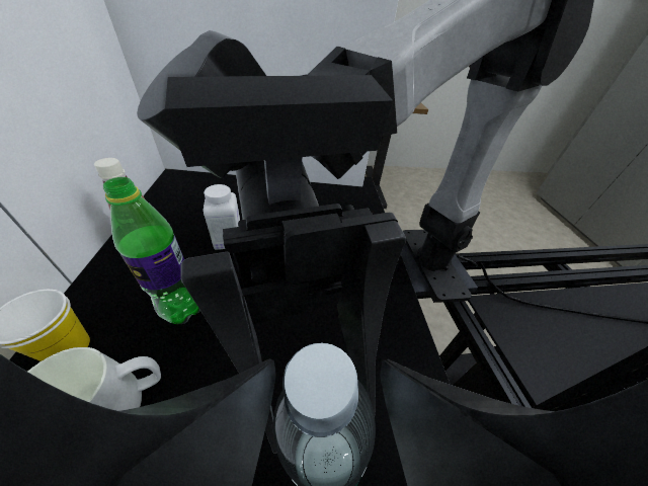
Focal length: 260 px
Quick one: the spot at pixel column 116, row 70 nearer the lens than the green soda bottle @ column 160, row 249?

no

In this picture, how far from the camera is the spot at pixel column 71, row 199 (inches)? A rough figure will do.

That's 18 inches.

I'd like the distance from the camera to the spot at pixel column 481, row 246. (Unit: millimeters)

The spot at pixel column 481, row 246 sits about 1784 millimeters away.

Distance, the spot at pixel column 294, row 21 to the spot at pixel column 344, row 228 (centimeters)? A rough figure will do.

Roughly 60 centimeters in a straight line.

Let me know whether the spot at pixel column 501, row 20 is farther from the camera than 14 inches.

no

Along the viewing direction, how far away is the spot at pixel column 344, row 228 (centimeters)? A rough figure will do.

Its depth is about 13 centimeters.

